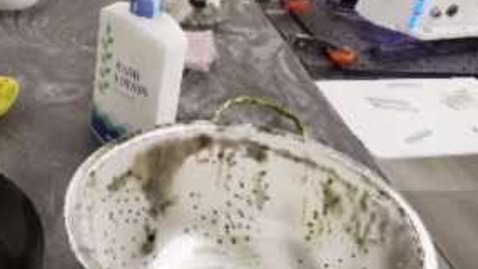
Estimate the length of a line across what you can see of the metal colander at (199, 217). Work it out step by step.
Actual size ≈ 24.5 cm
Edge pixels: (63, 217), (419, 217)
Size in the image = 419 - 63 = 356 px
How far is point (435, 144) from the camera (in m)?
0.961
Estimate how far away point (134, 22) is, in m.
0.667
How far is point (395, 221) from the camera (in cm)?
51.9
